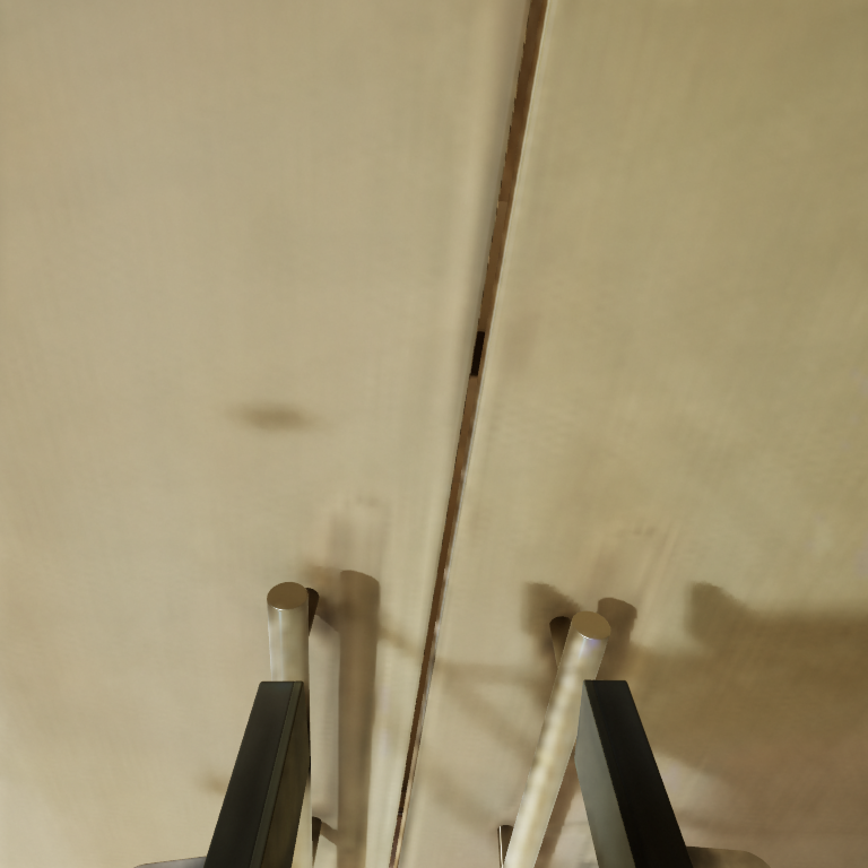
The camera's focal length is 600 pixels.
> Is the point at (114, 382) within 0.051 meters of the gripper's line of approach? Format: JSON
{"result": false}
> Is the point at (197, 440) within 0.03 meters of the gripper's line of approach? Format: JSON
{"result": false}
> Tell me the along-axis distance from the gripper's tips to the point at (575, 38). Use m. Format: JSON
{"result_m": 0.081}
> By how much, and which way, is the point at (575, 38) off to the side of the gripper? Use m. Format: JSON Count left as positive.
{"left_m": -0.030}
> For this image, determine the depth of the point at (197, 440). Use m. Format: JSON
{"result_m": 0.187}
